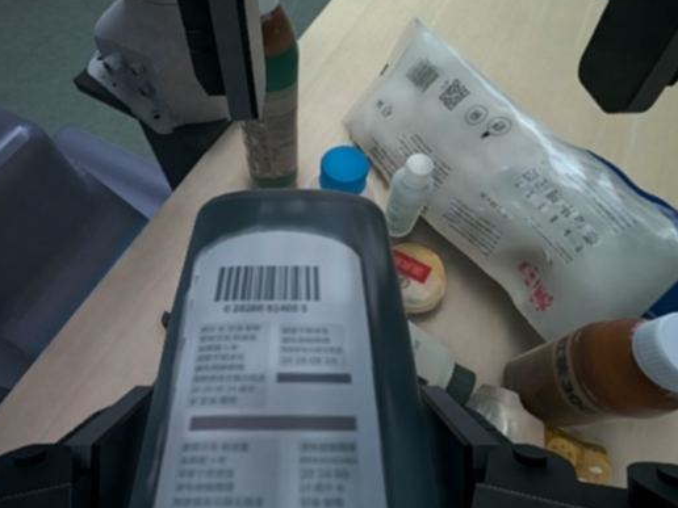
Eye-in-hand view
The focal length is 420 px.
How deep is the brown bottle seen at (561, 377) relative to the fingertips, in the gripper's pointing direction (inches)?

6.7

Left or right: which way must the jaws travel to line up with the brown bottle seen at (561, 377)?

right

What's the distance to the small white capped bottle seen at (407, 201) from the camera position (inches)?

14.8

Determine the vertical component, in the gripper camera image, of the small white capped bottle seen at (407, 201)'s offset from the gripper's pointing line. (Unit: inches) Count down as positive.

-3.6

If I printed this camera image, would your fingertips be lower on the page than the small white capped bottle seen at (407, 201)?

yes

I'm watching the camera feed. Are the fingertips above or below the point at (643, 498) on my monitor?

above

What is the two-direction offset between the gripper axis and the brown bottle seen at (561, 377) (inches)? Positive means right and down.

6.9, 1.5

